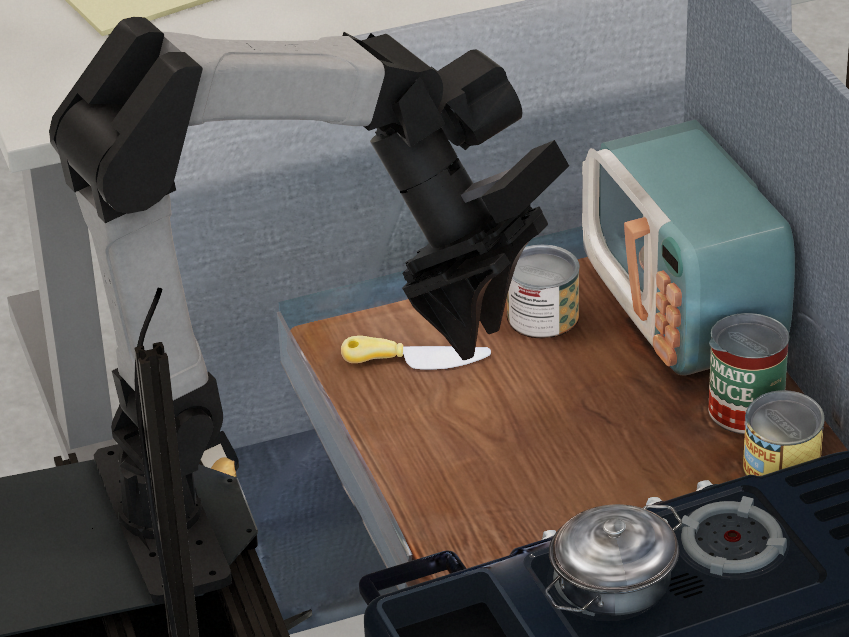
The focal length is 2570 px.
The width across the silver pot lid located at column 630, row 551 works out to 9 centimeters.
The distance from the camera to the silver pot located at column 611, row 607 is 194 centimeters.
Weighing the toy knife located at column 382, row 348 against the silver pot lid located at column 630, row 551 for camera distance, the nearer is the silver pot lid.
